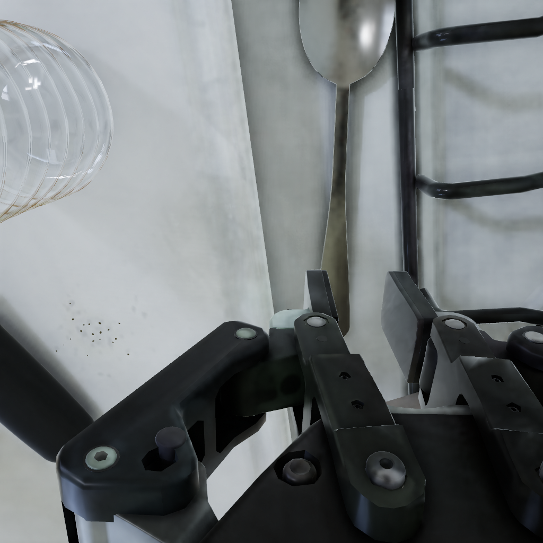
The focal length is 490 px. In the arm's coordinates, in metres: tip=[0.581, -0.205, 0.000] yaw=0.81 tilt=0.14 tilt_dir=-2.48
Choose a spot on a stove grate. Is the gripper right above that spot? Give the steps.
Stove grate: pixel (406, 141)
Going straight down, the gripper lands at: (348, 238)
Offset right in the picture ≈ 0.022 m
Offset up in the picture ≈ 0.047 m
Picture right, in the arm's axes = (cos(yaw), sin(yaw)) = (cos(0.81), sin(0.81)) = (0.689, 0.724)
Picture up, in the arm's axes = (-sin(yaw), cos(yaw)) = (-0.724, 0.689)
Move = offset right * picture right + offset up * picture up = 0.022 * (0.689, 0.724) + 0.047 * (-0.724, 0.689) = (-0.019, 0.048) m
Target = tip + move = (0.581, -0.205) + (-0.019, 0.048) = (0.562, -0.157) m
Distance to move = sqrt((-0.019)^2 + 0.048^2) = 0.052 m
Lined up (within 0.02 m)? 0.052 >= 0.02, so no
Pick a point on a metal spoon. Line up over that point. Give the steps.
Metal spoon: pixel (330, 33)
Going straight down, the gripper lands at: (348, 238)
Offset right in the picture ≈ -0.015 m
Offset up in the picture ≈ 0.089 m
Picture right, in the arm's axes = (cos(yaw), sin(yaw)) = (cos(0.81), sin(0.81)) = (0.689, 0.724)
Picture up, in the arm's axes = (-sin(yaw), cos(yaw)) = (-0.724, 0.689)
Move = offset right * picture right + offset up * picture up = -0.015 * (0.689, 0.724) + 0.089 * (-0.724, 0.689) = (-0.075, 0.050) m
Target = tip + move = (0.581, -0.205) + (-0.075, 0.050) = (0.506, -0.155) m
Distance to move = sqrt((-0.075)^2 + 0.050^2) = 0.090 m
Lined up before the move (within 0.02 m)? 0.090 >= 0.02, so no
